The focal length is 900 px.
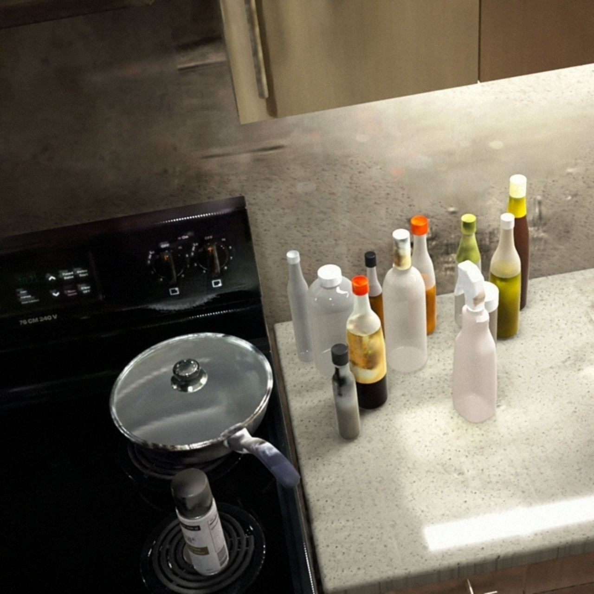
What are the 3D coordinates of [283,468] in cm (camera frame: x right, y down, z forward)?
(-1.9, 23.7, 125.0)

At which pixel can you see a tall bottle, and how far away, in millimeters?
[406,285], 1494 millimeters

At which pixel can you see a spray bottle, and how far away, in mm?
[478, 361], 1413 mm

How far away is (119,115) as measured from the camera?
4.734 ft

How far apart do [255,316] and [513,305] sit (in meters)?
0.46

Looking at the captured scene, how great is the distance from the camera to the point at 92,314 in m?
1.51

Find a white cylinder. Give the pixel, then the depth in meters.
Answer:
(198, 500), 1.161 meters

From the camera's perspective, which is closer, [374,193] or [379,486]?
[379,486]

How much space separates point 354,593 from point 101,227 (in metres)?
0.69

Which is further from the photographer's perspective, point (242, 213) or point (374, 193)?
point (374, 193)

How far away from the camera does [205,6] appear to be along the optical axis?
53.24 inches

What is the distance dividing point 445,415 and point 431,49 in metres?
0.65

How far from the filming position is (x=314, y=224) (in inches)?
63.96

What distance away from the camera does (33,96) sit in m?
1.40

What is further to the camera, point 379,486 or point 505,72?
point 379,486

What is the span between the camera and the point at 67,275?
1.48 meters

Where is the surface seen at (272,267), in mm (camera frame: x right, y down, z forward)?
(-45, -54, 1672)

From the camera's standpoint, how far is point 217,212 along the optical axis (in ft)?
4.81

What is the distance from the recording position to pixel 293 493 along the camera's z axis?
4.460ft

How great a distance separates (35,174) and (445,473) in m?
0.82
